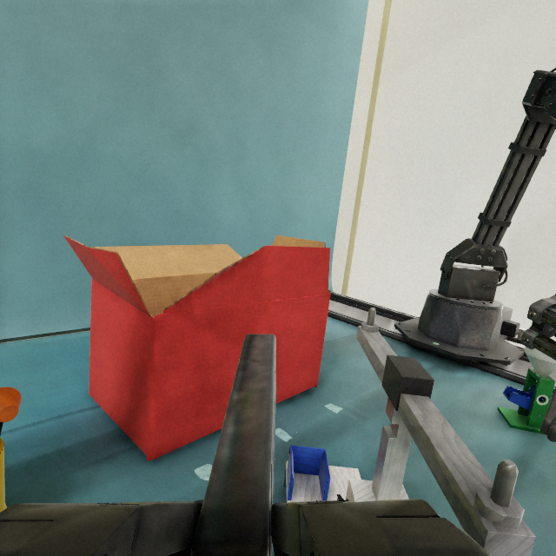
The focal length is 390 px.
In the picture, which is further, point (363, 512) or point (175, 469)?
point (175, 469)

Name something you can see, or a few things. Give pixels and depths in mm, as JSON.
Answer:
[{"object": "box", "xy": [188, 367], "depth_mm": 348}, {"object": "black usb hub", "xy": [230, 524], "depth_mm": 110}]

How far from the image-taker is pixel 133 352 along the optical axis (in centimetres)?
34.7

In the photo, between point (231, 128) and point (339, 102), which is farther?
point (339, 102)

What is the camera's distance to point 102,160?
608 millimetres

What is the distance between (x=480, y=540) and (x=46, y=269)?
2.054ft

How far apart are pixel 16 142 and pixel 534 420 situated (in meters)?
0.755

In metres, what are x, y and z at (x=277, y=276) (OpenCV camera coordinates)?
(0.000, -0.001, 0.409)

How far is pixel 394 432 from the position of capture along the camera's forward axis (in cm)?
20.7

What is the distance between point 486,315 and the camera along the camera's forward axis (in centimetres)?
64.7

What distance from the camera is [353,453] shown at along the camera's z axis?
1.266 feet

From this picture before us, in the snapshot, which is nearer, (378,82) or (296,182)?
(296,182)

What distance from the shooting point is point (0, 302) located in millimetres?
545

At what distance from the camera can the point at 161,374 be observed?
1.078 feet

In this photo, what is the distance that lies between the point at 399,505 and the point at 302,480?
25.8cm

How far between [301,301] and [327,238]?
0.624 meters

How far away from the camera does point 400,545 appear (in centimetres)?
6.1

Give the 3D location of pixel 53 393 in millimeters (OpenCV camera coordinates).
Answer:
(-249, 128, 432)
